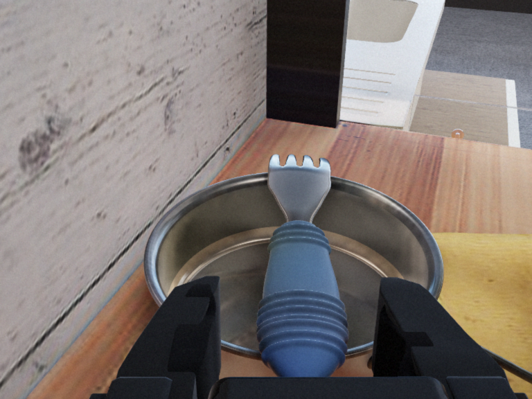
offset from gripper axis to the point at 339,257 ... right by 2.3 centimeters, down by 3.0 centimeters
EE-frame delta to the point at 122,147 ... left by 5.9 centimeters, up by 2.3 centimeters, forward by 7.5 centimeters
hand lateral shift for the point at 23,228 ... left by 7.7 centimeters
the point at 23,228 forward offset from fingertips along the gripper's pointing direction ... 2.6 centimeters
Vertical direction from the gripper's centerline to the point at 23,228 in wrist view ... up
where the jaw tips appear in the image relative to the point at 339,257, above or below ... below
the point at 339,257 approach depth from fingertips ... 9.0 centimeters
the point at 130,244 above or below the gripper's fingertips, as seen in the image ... above
